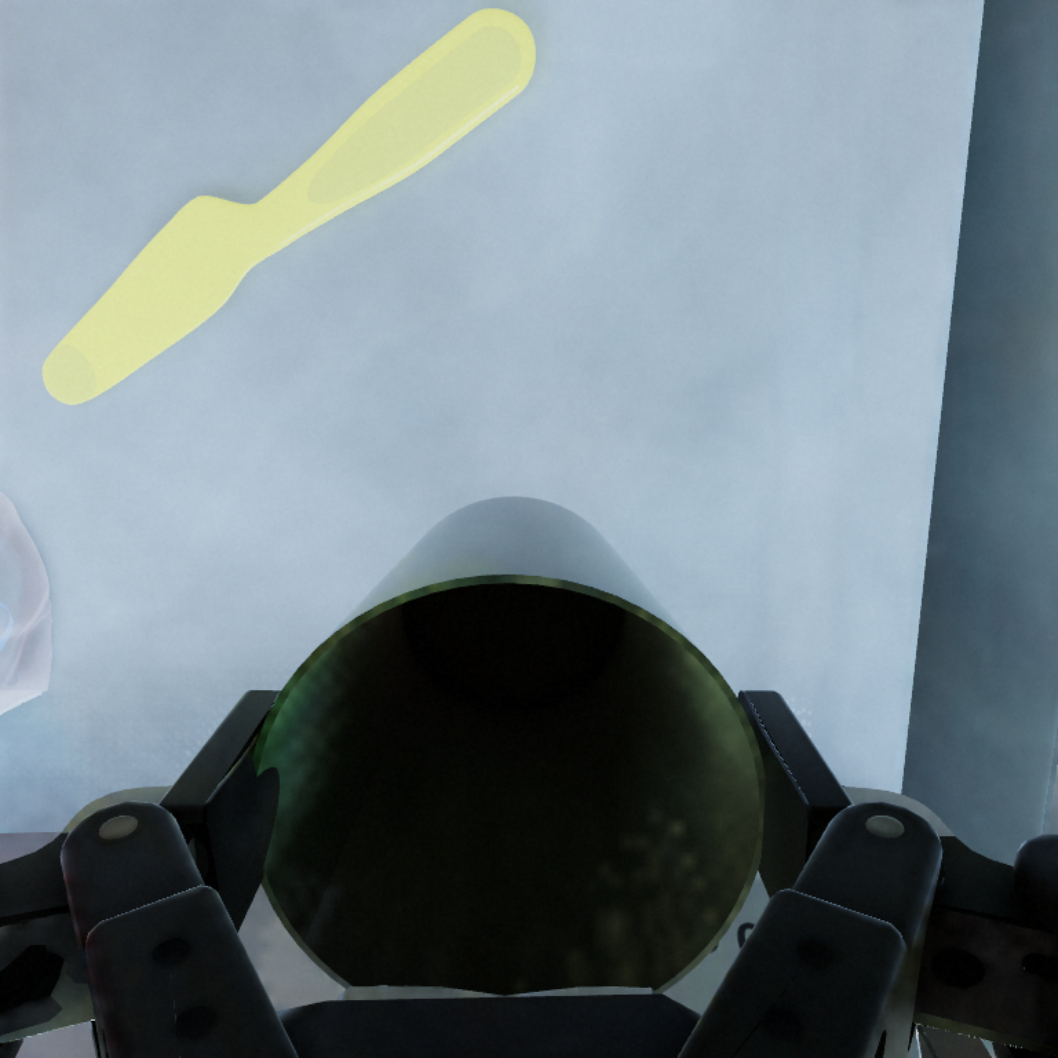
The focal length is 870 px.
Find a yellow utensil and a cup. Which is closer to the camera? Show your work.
Yellow utensil: at (394, 145), depth ≈ 23.6 cm
Cup: at (582, 744), depth ≈ 20.3 cm
Comparison: 20.3 < 23.6
Answer: cup
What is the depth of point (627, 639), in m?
0.214
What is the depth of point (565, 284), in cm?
25.1
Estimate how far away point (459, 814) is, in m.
0.183
